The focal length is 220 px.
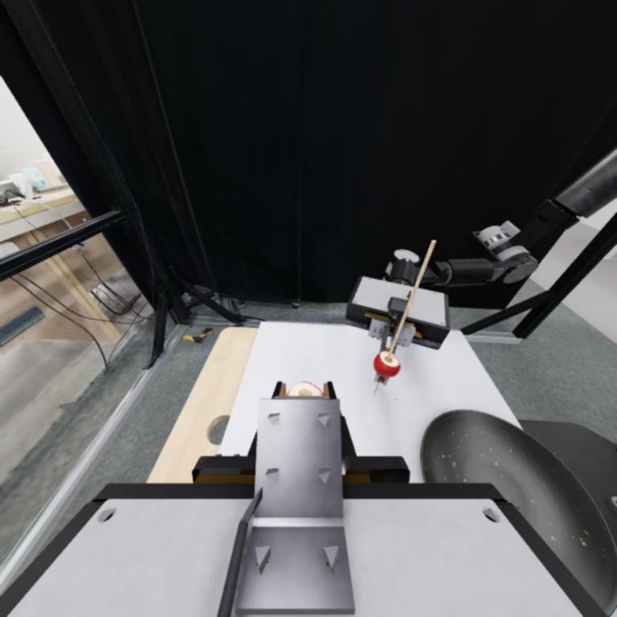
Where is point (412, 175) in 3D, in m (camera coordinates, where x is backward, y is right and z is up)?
(-1.060, 0.501, 0.641)

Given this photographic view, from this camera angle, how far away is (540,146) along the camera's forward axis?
0.968 m

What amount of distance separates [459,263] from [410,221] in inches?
32.87

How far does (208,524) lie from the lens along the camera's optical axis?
6.7 cm

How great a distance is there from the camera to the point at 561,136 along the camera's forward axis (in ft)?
3.063

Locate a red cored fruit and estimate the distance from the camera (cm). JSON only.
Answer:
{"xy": [382, 357], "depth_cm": 25.1}

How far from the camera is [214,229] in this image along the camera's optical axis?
4.079ft

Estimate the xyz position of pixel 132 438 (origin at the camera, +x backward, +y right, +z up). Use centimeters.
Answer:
(-91.4, -73.0, -53.9)

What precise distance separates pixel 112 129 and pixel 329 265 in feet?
3.914

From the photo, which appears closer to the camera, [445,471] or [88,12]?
[445,471]

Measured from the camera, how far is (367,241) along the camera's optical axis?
50.88 inches

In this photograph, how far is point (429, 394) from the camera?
0.415 m

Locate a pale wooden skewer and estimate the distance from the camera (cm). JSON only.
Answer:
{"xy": [430, 249], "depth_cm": 15.9}

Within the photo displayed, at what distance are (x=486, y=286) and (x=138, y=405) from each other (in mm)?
2078

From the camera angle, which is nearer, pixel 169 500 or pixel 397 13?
pixel 169 500

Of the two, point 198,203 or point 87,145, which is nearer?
point 87,145

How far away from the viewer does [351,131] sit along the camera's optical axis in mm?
955

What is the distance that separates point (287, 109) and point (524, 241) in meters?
0.952

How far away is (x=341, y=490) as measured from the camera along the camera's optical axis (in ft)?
0.222
